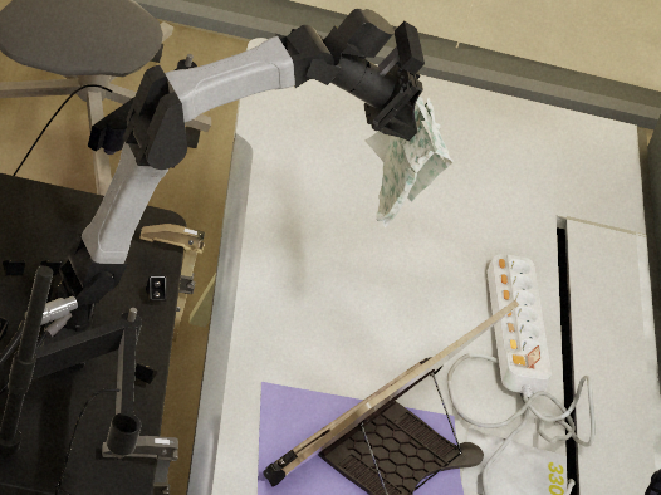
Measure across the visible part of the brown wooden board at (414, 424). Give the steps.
Physical size ≈ 16.6 cm
Opposite edges: (387, 383), (445, 470)
Size in pixels = √((445 − 387)² + (470 − 383)²) = 105 px
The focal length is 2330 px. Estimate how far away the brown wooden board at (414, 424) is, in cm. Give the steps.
Depth = focal length × physical size ÷ size in pixels = 2330 × 16.6 ÷ 105 = 368.4 cm
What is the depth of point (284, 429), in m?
3.592
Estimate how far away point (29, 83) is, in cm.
510.3
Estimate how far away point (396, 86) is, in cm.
349.3
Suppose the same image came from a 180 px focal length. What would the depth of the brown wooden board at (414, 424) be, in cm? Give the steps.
Depth = focal length × physical size ÷ size in pixels = 180 × 16.6 ÷ 105 = 28.5 cm
